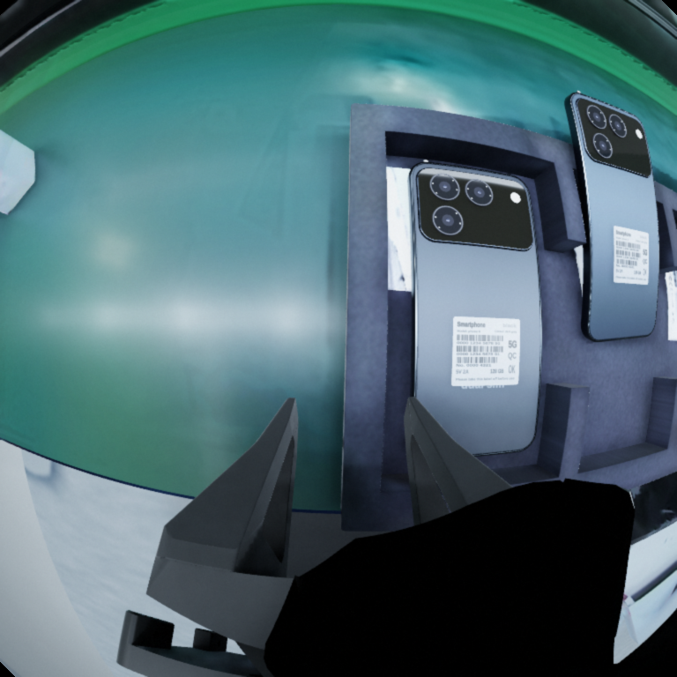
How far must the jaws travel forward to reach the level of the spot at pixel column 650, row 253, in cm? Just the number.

5.9

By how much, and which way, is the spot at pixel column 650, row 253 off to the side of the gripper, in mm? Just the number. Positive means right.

204

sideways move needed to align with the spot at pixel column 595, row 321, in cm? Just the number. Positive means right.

14.9

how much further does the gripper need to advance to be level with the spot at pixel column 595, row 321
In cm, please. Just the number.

4.1

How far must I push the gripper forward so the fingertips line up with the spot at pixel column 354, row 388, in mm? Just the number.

12

